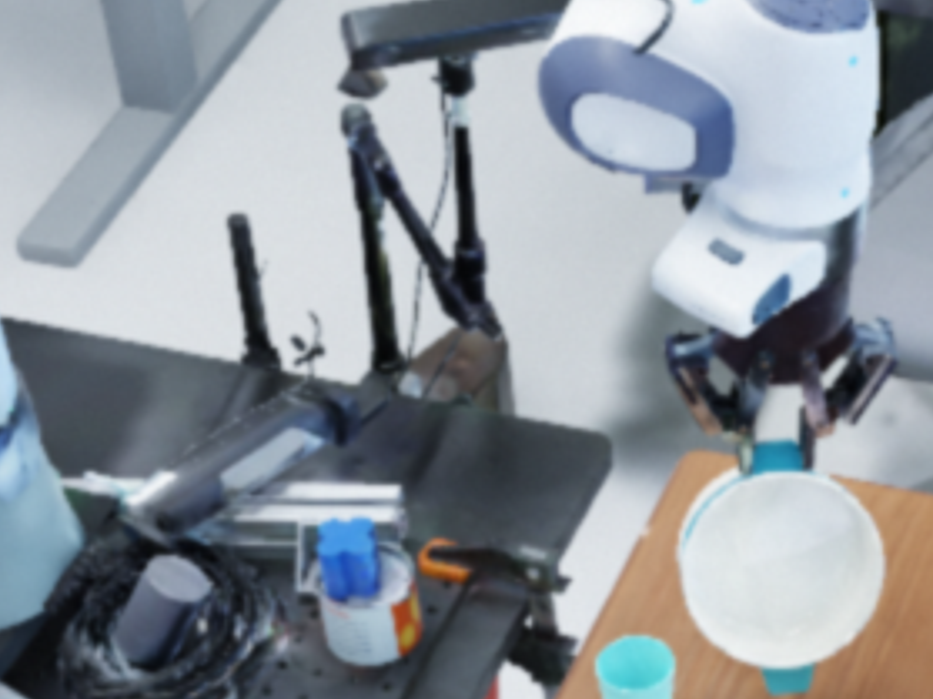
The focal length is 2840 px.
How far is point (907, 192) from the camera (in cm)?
267.1
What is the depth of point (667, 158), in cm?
150.3
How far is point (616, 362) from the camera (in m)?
3.284
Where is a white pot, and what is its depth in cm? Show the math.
Pixel: (794, 593)
Edge pixels: (702, 495), (855, 638)
Apparent span = √((855 − 702)² + (638 − 495)²) = 209 px
Real span ≈ 13.0 cm
Depth = focal length × real span ÷ apparent span = 2840 × 13.0 ÷ 209 = 176.7 cm
